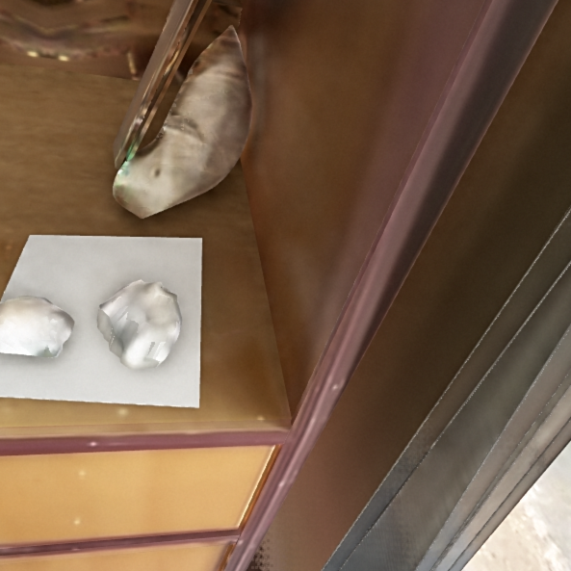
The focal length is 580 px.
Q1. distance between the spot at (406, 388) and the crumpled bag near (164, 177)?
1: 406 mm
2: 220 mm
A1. 2

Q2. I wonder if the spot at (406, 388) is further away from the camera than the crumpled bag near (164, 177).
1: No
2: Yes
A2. 1

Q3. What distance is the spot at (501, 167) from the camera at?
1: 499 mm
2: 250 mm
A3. 2

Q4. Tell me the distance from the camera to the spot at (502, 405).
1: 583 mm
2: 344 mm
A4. 2

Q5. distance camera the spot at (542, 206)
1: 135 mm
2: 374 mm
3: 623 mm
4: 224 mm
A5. 4

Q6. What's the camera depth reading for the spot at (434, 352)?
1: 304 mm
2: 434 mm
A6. 1

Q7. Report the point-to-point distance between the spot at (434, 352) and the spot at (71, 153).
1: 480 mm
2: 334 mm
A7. 2

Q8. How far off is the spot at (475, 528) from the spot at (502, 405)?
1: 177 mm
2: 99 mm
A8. 1

